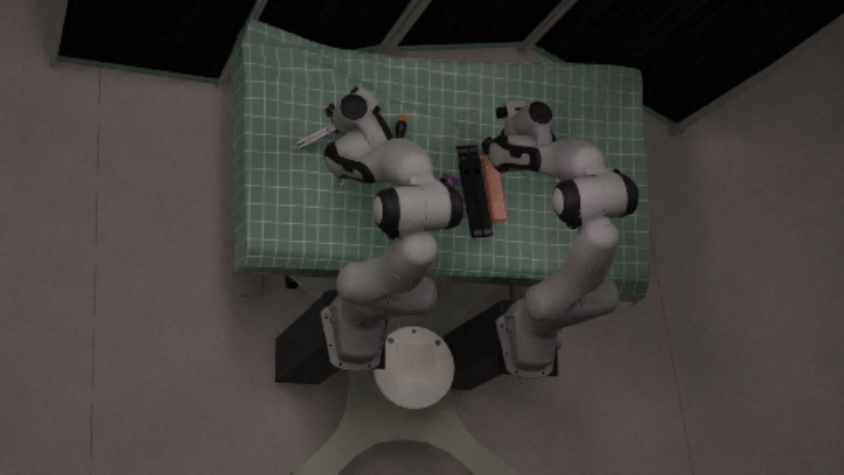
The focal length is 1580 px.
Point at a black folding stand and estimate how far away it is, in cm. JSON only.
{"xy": [480, 223], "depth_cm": 445.9}
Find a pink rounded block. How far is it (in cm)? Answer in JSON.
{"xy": [500, 206], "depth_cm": 448.4}
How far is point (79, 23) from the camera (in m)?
4.661
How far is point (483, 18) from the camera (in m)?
5.138
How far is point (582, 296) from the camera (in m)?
4.017
